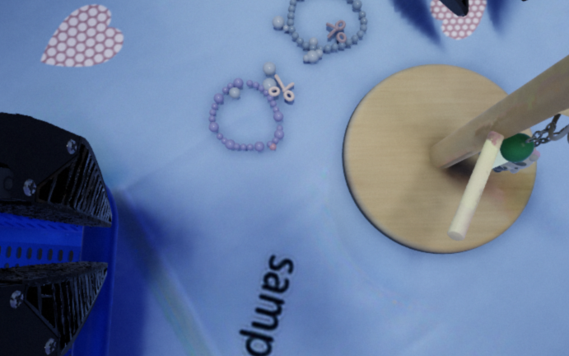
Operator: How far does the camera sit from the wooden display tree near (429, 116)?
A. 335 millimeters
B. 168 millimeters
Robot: A
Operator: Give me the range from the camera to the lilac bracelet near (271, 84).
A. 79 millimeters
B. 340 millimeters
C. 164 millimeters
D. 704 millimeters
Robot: B
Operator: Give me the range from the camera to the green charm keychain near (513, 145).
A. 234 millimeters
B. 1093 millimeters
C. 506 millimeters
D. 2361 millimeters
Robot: A
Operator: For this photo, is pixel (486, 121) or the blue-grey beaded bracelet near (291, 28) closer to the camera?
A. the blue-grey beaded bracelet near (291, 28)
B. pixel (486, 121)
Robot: B
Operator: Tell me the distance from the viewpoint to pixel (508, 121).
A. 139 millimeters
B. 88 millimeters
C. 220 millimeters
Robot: C
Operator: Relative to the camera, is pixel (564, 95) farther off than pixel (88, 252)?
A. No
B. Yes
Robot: A
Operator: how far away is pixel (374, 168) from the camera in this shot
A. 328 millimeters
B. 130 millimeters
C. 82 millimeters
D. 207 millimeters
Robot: A
